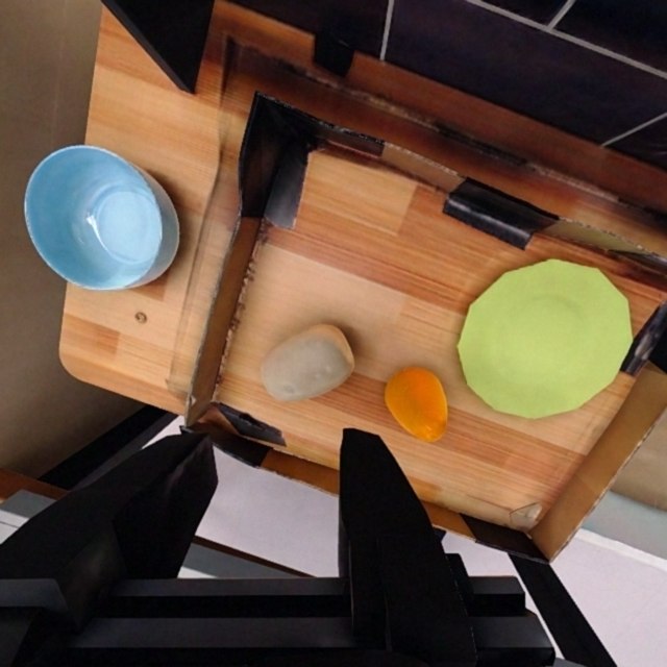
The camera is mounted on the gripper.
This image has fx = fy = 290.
Tell me how much farther the gripper must advance to line up with the beige potato. 67 millimeters
Which direction, left or right, aligns the end effector with the green plate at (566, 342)? right
How much left-right adjustment before the fingers are lined up with the cardboard fence at (265, 136)? 18 millimeters to the left
Which direction along each gripper axis, and how far, to get the fingertips on the blue bowl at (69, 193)? 133 millimeters to the left; 88 millimeters up; 107 millimeters forward
In the gripper's frame of reference, is the green plate up or down from the jaws' axis, and how much? 3 millimeters up
Left/right offset of point (526, 189) with respect to the end effector? 125 millimeters to the right
I want to know the distance between the gripper fingertips and point (459, 256). 148 millimeters
